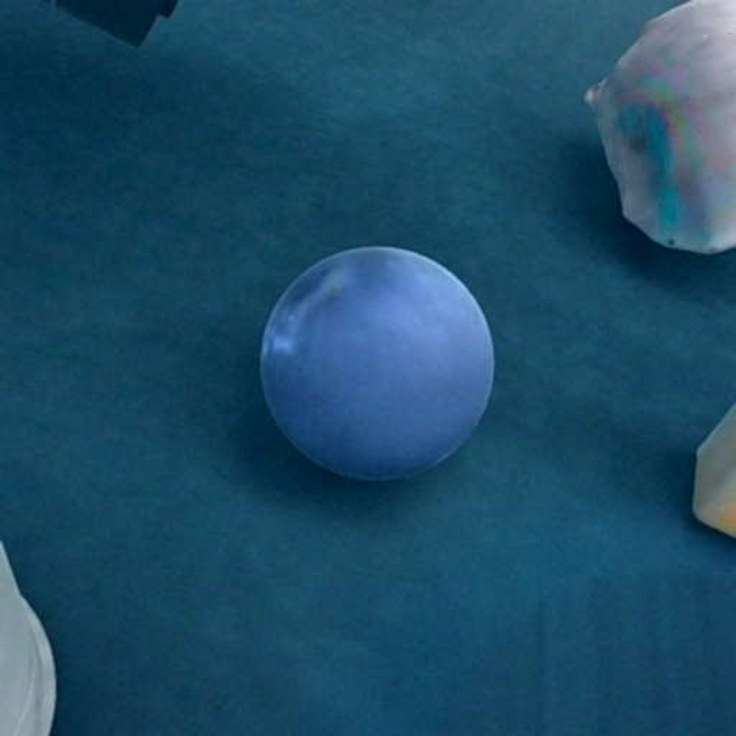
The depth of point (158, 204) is 11.8 in.
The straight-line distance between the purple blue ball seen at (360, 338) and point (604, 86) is 9.0 in.
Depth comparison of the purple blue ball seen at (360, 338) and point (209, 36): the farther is point (209, 36).
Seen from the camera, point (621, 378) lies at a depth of 11.7 in.
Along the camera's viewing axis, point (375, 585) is 8.5 in out.
